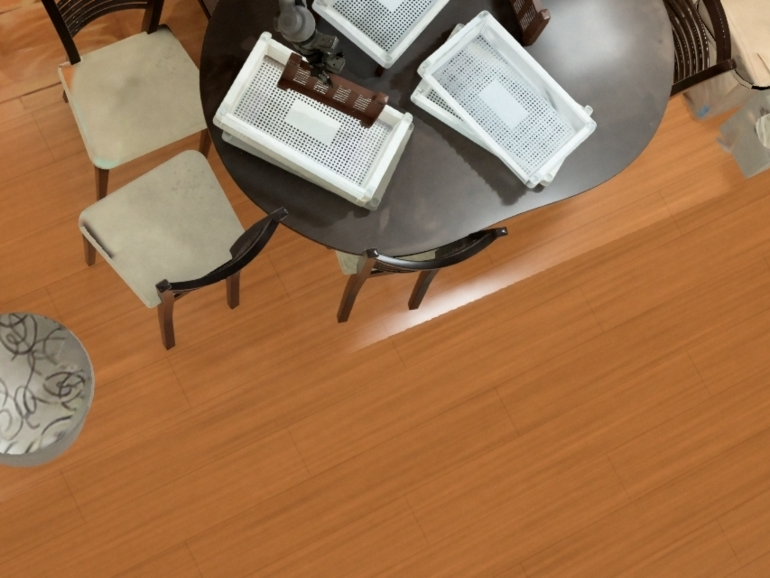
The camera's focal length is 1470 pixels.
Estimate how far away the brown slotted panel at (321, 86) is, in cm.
420.4
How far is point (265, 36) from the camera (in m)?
4.33
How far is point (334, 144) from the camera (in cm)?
438.4
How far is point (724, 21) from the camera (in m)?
4.79
